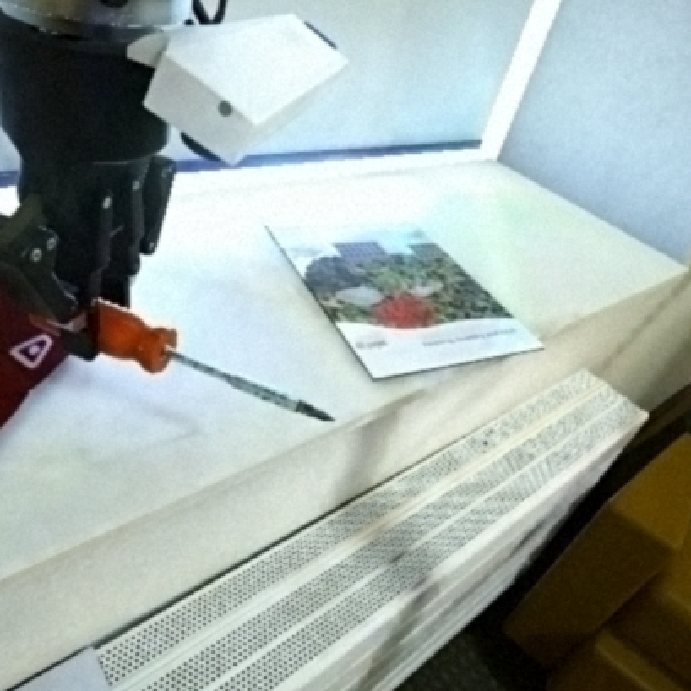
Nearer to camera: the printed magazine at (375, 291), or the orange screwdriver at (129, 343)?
orange screwdriver
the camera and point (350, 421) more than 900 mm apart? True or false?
False.
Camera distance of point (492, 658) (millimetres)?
1171
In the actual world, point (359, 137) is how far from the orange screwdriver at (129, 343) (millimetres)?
612
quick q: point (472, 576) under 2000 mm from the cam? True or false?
True.
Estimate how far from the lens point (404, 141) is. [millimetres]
898
